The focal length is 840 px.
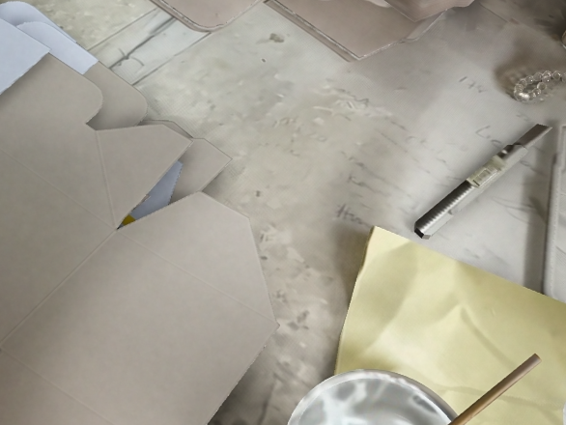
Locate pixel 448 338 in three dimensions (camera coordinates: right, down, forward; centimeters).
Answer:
(7.7, 5.8, 39.1)

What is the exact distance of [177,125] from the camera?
420mm

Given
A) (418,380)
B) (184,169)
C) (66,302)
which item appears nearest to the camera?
(66,302)

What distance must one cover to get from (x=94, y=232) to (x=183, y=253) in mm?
40

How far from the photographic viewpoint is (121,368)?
12.78 inches

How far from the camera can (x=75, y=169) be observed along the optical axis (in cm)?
38.1

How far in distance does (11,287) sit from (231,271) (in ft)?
0.298

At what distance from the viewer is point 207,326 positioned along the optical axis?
341 millimetres

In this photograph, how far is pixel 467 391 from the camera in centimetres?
37.9

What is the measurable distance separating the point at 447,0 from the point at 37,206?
0.297 metres

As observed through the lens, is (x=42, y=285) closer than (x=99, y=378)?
No

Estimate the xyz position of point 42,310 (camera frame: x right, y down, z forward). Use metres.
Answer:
(-0.097, 0.039, 0.336)

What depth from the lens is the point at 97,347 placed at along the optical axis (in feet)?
1.081

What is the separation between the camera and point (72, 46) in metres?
0.425

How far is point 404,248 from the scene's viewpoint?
409 mm

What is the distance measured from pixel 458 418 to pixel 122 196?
0.177 m

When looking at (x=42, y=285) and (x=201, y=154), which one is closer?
(x=42, y=285)
